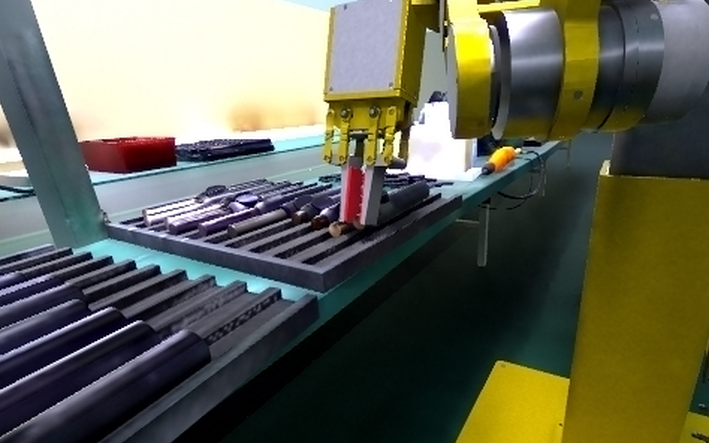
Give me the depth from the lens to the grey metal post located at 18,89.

In this image, the depth of the grey metal post located at 18,89 is roughly 47.4 centimeters.

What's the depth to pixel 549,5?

The camera sees pixel 549,5 at a depth of 24.1 centimeters.

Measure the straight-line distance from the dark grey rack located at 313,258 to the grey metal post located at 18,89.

A string stretched from the dark grey rack located at 313,258 to the grey metal post located at 18,89 would measure 38.1 centimeters.

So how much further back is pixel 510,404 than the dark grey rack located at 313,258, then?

Relative to the dark grey rack located at 313,258, pixel 510,404 is further back by 41.3 centimeters.

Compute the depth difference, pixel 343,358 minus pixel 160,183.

From the viewpoint, pixel 343,358 is farther than pixel 160,183 by approximately 45.5 centimeters.

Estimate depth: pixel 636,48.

Along the camera's viewing axis, pixel 636,48 is 21.6 centimeters out.

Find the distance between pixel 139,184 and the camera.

In camera coordinates, pixel 139,184 has a depth of 100.9 centimeters.

